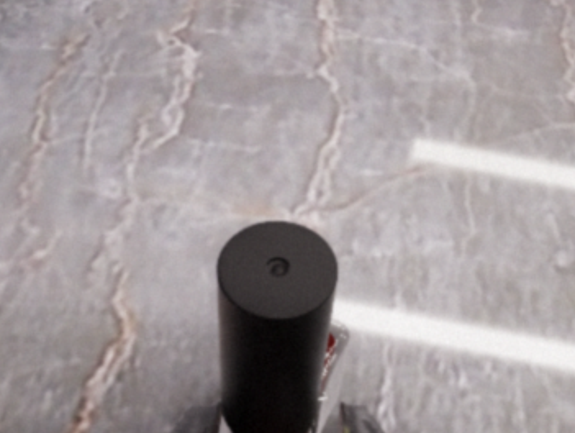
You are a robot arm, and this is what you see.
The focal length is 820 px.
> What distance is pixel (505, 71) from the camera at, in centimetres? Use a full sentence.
The camera sees pixel (505, 71) at a depth of 22.2 centimetres.
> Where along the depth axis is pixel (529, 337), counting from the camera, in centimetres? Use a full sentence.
Pixel (529, 337) sits 17.0 centimetres from the camera.
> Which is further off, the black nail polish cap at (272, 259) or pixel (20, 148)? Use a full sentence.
Measured from the camera, the farther of the black nail polish cap at (272, 259) and pixel (20, 148) is pixel (20, 148).
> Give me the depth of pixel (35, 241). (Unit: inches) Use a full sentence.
In camera coordinates, pixel (35, 241) has a depth of 7.1 inches.
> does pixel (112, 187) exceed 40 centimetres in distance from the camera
No
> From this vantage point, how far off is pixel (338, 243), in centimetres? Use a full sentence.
The camera is separated from pixel (338, 243) by 18.3 centimetres.
